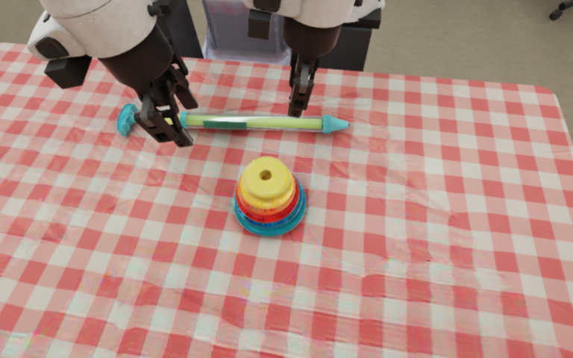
What is the distance between the camera and the toy pump near (265, 119)?
~594 mm
What is the distance between the camera and the red ring disc near (284, 211)?
~489 mm
What is the distance between the camera and the blue ring disc near (257, 223)?
~498 mm
What is the distance between the camera and the pale yellow ring disc near (257, 172)?
~472 mm
What is the distance between the camera and the teal ring disc near (266, 234)?
~505 mm
What is the distance between the camera and the yellow ring disc near (290, 187)?
~476 mm
